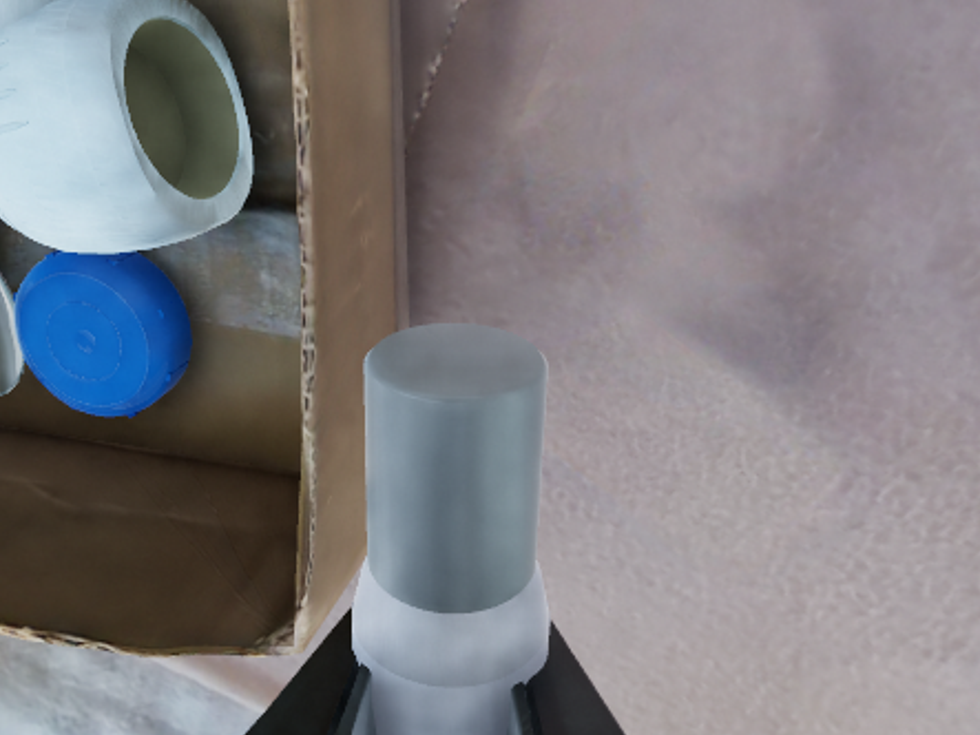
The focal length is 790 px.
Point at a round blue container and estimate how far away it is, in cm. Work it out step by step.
Position in the image: (124, 326)
Edges: (16, 334), (192, 334)
Size in the image = 192 - 16 = 176 px
Real size: about 4.9 cm
Distance from the camera = focal length * real size / size in the image = 790 * 4.9 / 176 = 22.0 cm
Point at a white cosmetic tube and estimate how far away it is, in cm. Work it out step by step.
Position in the image: (408, 660)
Edges: (353, 651), (548, 651)
Size in the image = 548 - 353 = 195 px
Real size: about 1.8 cm
Distance from the camera = focal length * real size / size in the image = 790 * 1.8 / 195 = 7.3 cm
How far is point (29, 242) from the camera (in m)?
0.227
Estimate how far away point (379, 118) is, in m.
0.171
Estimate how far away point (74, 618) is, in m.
0.182
